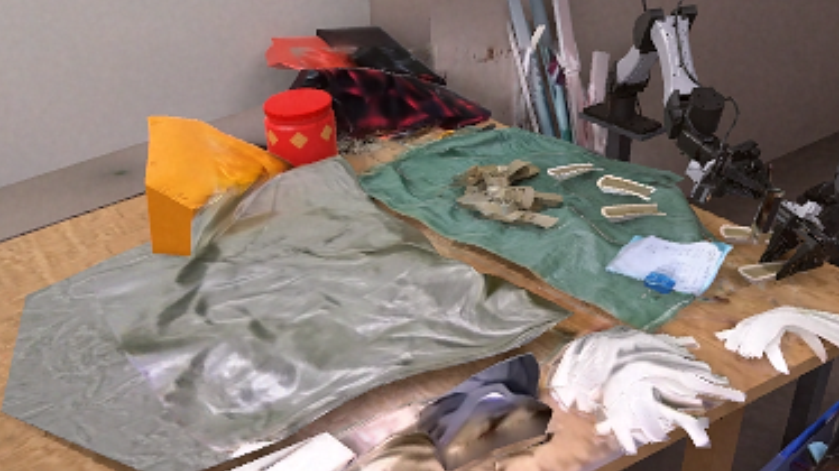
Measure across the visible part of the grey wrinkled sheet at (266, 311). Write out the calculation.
True span ≈ 85.8 cm
Opposite edges: (7, 414), (433, 246)
Apparent span = √((433 − 7)² + (414 − 246)²) = 458 px
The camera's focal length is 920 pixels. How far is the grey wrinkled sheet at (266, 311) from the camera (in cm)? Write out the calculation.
Depth = focal length × true span ÷ apparent span = 920 × 85.8 ÷ 458 = 172.3 cm
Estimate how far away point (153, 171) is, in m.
1.917
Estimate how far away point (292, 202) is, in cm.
206.8
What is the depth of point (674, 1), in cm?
287.5
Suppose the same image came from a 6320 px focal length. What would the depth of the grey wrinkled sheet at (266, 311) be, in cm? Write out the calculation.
Depth = focal length × true span ÷ apparent span = 6320 × 85.8 ÷ 458 = 1184.0 cm
